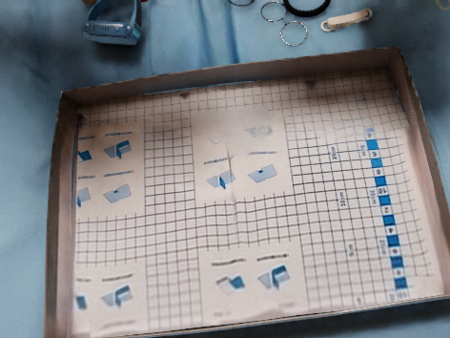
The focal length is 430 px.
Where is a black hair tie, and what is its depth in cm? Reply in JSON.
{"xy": [319, 10], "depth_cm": 47.6}
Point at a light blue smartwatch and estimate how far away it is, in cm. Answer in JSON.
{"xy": [118, 30], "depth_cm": 43.2}
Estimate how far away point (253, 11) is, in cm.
49.4
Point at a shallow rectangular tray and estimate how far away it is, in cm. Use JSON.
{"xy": [351, 231], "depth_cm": 39.3}
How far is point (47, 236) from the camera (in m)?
0.384
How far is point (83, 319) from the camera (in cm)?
38.9
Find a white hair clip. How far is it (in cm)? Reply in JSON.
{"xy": [339, 21], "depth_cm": 47.0}
